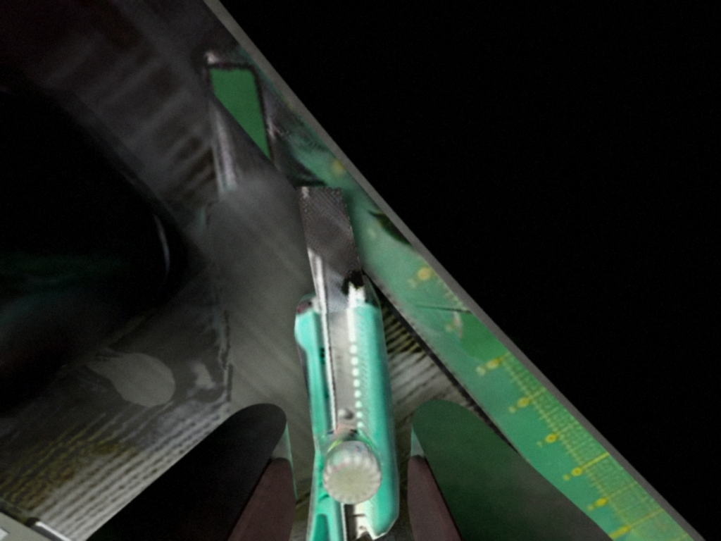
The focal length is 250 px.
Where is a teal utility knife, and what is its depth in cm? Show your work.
Location: (348, 470)
Edges: (301, 365), (387, 359)
Span in pixels = √((387 − 301)² + (365 − 359)²) = 86 px
Actual span ≈ 3.3 cm
Distance = focal length × actual span / span in pixels = 250 × 3.3 / 86 = 9.6 cm
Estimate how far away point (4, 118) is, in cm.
6.6
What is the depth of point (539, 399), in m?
0.109
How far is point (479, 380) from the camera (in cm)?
10.6
